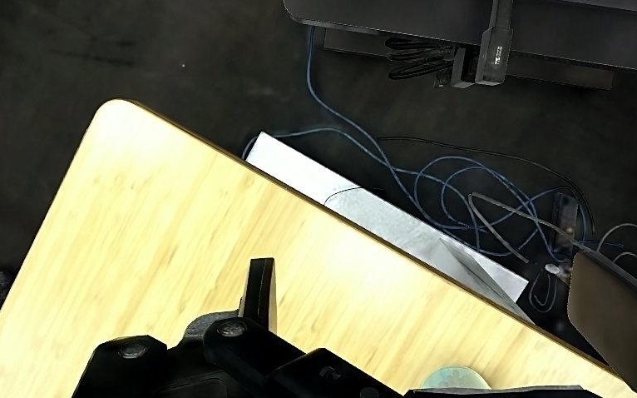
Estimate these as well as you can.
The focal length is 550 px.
Depth of the spot at column 426, row 27 from the viewer?
Options: 212 mm | 453 mm | 969 mm | 2072 mm
Answer:
453 mm
Of the two, the spot at column 285, row 63 and the spot at column 630, row 18, which one is farther back?
Options: the spot at column 630, row 18 | the spot at column 285, row 63
Answer:
the spot at column 285, row 63
i need the depth for the spot at column 375, row 82
Options: 418 mm | 249 mm | 1178 mm | 702 mm
Answer:
1178 mm
